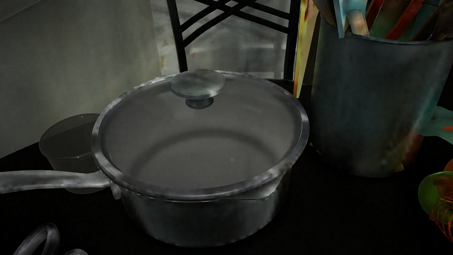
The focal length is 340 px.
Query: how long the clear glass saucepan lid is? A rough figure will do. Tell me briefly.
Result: Probably 19 cm.
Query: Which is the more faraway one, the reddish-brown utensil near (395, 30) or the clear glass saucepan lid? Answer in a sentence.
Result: The reddish-brown utensil is the more distant one.
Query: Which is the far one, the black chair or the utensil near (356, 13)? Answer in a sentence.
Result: The black chair is the more distant one.
